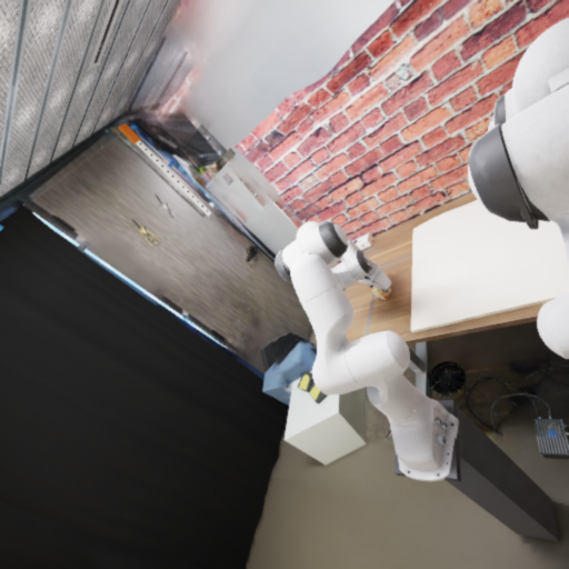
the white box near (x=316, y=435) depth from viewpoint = 1.92 metres.
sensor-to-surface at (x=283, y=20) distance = 1.76 metres.
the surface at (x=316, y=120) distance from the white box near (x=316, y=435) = 1.71 metres.
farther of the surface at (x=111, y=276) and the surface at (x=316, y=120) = The surface at (x=111, y=276).
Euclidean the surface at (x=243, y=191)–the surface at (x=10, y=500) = 2.33 metres.
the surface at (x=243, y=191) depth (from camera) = 2.70 metres.
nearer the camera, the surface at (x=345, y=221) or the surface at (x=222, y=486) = The surface at (x=345, y=221).
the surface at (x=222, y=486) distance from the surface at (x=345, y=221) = 1.85 metres.
